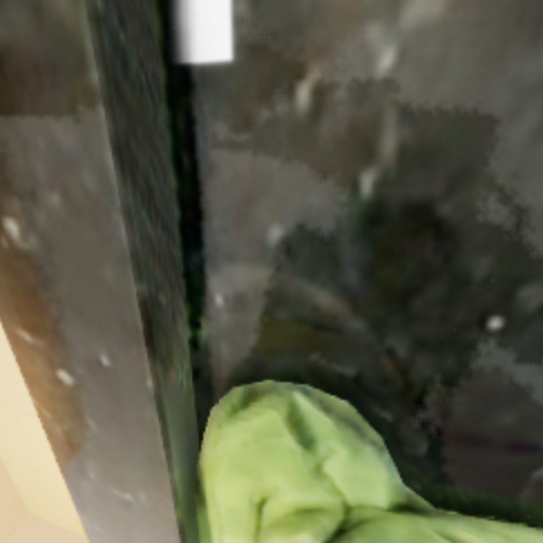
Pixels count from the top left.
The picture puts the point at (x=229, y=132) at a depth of 2.6 inches.
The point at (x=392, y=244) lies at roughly 2.8 inches from the camera.
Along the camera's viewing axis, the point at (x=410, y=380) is 3.3 inches out.
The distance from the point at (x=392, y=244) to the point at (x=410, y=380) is 1.3 inches.
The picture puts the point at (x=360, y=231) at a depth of 2.8 inches.
